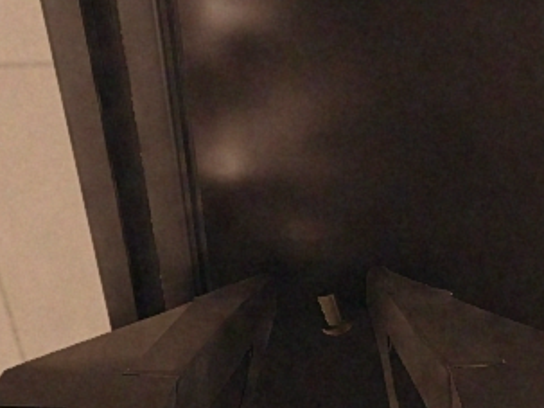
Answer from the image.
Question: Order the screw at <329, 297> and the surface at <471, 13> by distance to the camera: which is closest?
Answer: Looks like the surface at <471, 13>.

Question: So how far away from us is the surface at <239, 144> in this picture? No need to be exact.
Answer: Looks like 6 inches.

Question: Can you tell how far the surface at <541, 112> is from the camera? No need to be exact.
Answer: Roughly 6 inches.

